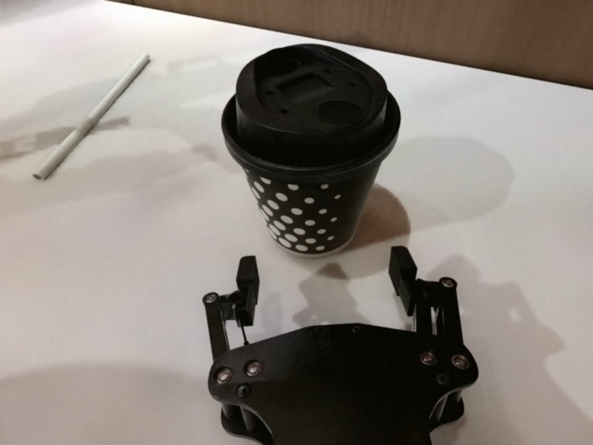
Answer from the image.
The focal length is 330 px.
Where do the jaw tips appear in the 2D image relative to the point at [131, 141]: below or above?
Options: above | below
below
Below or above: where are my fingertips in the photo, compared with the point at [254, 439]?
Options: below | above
above
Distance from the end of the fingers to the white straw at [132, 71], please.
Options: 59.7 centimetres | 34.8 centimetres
34.8 centimetres
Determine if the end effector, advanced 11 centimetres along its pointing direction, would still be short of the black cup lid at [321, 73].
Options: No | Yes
No
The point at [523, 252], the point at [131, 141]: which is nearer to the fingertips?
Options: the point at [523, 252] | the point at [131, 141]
the point at [523, 252]
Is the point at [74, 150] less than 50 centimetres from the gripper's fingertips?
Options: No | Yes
Yes
